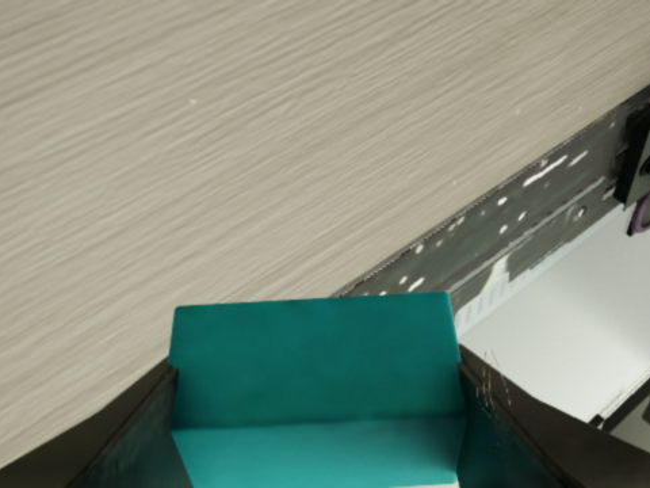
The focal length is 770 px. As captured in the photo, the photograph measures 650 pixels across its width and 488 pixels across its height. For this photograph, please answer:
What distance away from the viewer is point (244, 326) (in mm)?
137

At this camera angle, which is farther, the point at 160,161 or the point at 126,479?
the point at 160,161

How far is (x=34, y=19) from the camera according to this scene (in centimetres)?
20.1

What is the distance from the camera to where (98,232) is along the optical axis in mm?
256

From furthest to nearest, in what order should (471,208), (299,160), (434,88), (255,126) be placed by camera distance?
1. (471,208)
2. (434,88)
3. (299,160)
4. (255,126)

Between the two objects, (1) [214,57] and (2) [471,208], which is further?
(2) [471,208]

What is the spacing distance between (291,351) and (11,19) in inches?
4.85

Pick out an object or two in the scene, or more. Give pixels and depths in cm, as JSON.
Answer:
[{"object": "teal block", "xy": [358, 354], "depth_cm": 13.2}]

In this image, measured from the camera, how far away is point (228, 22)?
0.242 meters

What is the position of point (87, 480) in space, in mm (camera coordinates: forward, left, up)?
(88, 27, -27)

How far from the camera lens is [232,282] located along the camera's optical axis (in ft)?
1.044

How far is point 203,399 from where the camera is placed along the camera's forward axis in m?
0.128

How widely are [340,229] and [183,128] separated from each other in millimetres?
112

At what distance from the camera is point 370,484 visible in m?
0.141

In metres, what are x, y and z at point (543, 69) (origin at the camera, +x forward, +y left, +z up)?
(0.386, -0.110, 0.088)

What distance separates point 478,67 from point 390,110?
0.054 metres

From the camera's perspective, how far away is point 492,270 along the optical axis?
47.2 centimetres

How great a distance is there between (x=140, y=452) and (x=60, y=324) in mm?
173
